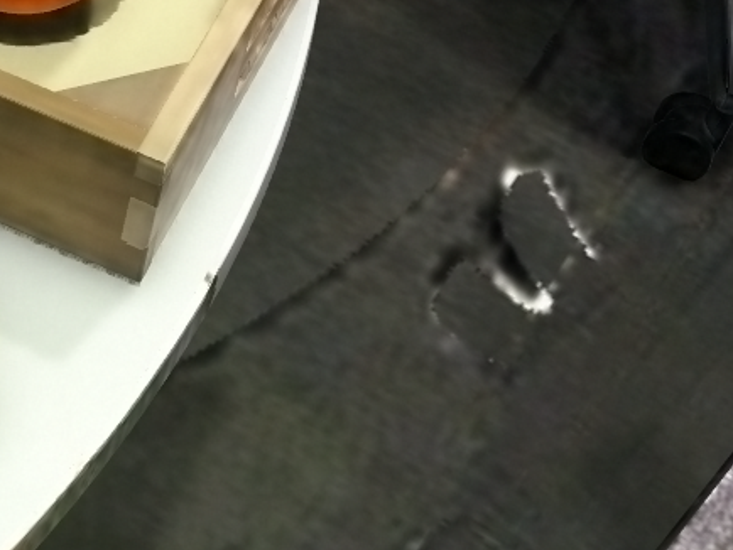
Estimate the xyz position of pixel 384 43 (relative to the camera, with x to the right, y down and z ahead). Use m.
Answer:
(0.015, -0.196, 1.682)

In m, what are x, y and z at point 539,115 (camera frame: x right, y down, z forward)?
(0.144, -0.133, 1.671)

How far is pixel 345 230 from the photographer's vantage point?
1.549 metres

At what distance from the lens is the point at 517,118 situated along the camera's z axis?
1663 mm

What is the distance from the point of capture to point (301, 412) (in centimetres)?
143.8

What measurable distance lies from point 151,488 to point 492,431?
25.8cm

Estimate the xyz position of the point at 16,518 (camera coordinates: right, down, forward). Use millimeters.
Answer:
(-88, 61, 503)

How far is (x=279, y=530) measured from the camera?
4.514 ft

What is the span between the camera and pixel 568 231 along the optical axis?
160.0cm

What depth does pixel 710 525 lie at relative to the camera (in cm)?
48.6

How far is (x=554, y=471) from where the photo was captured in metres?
1.458

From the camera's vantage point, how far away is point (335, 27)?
1.680m

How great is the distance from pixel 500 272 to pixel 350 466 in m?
0.226

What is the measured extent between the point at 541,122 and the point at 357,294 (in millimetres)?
258

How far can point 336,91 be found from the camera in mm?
1636
